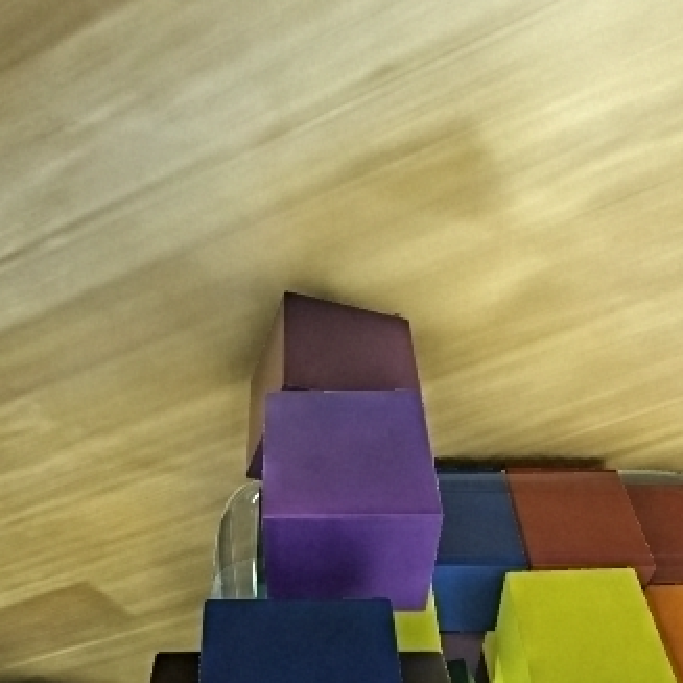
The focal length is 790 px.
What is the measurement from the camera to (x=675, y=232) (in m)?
0.146

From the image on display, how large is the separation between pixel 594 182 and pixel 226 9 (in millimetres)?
68

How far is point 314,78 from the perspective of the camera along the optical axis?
0.122 metres

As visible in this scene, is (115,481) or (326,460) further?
(115,481)

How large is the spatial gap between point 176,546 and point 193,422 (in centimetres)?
4.7

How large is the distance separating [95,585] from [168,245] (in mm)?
117

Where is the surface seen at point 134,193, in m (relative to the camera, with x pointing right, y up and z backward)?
(-0.036, 0.026, -0.134)

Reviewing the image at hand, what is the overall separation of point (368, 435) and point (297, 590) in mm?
26

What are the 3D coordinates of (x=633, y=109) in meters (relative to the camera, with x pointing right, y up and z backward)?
(0.046, 0.037, -0.129)

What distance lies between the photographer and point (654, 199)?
141 mm

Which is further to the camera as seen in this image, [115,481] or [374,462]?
[115,481]

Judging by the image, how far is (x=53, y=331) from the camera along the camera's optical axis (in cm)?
15.3

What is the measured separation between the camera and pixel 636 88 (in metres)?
0.127

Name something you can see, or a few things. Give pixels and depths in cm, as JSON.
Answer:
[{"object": "purple cube", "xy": [316, 496], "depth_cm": 11.4}]

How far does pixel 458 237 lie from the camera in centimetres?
14.4

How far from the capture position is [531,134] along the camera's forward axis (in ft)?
0.429

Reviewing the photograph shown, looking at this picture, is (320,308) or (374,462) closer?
(374,462)

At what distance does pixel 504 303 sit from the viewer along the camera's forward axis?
0.155m
